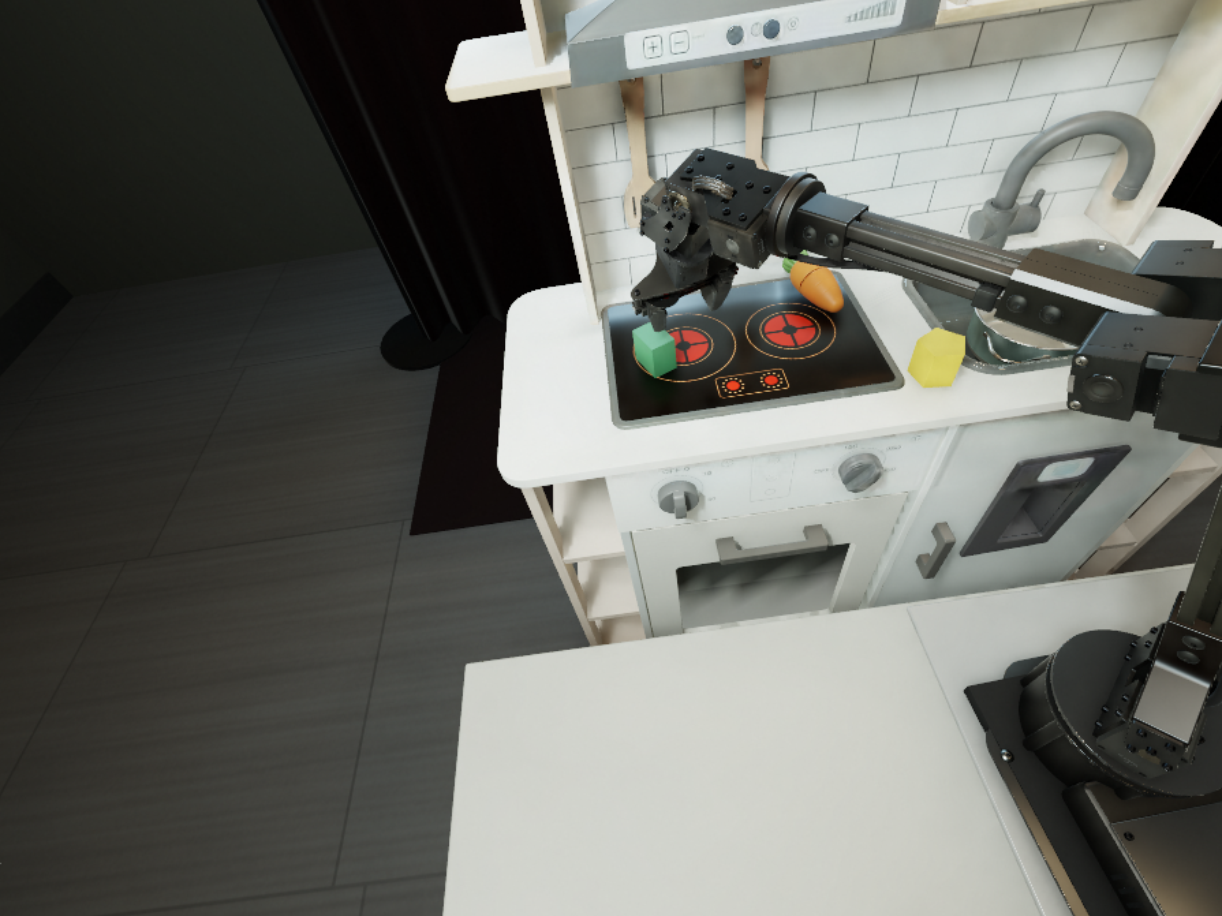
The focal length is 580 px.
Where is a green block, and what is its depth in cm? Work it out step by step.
Location: (660, 346)
Edges: (644, 324), (666, 372)
Apparent span = √((666 - 644)² + (372 - 324)²) = 53 px
Actual span ≈ 5.2 cm
Depth = focal length · actual span / apparent span = 580 · 5.2 / 53 = 56.9 cm
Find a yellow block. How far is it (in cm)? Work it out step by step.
Location: (940, 369)
Edges: (927, 387), (946, 330)
Apparent span = √((946 - 927)² + (387 - 330)²) = 60 px
Actual span ≈ 5.4 cm
Depth = focal length · actual span / apparent span = 580 · 5.4 / 60 = 52.2 cm
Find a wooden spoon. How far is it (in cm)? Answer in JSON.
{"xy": [754, 98], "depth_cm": 53.3}
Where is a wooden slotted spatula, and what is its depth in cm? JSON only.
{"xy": [638, 154], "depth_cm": 56.1}
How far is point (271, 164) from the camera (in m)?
1.743
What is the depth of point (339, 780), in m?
0.888
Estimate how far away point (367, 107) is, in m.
1.145
